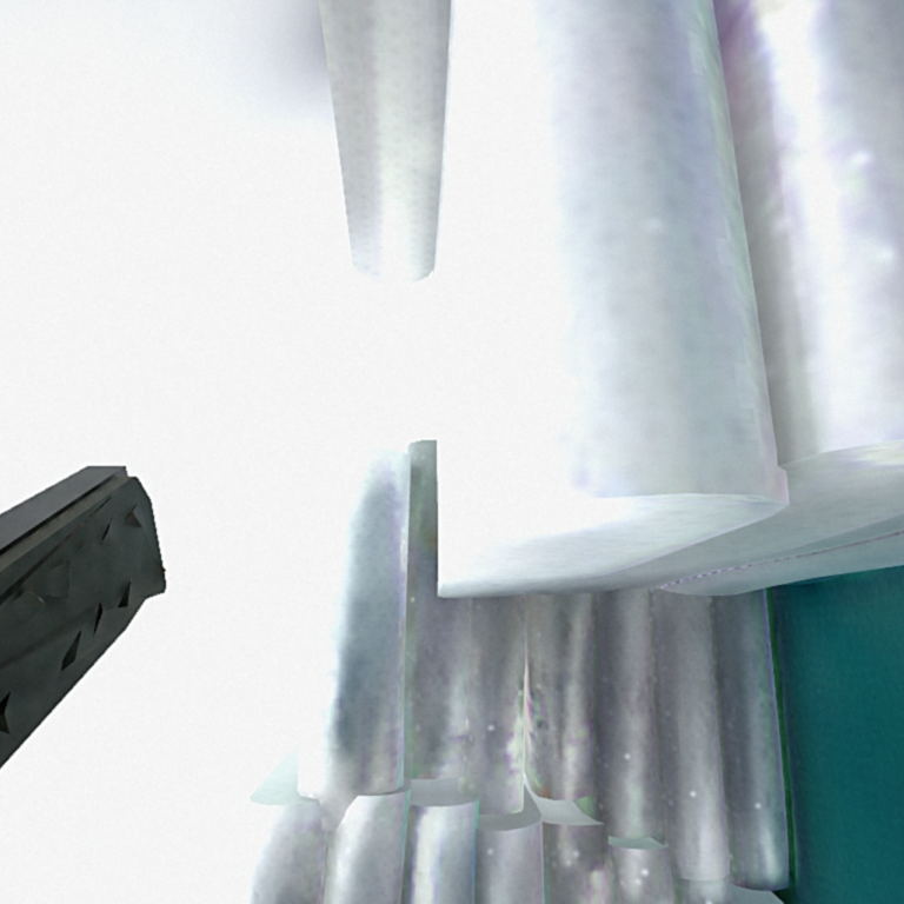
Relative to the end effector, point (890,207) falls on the right.
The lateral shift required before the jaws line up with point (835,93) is 50 mm to the right.
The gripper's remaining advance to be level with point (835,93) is 60 mm.
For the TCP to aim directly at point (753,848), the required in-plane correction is 134 mm to the right and 312 mm down.
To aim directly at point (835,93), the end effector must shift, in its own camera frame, up.
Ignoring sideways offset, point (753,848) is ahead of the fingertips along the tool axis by 199 mm.
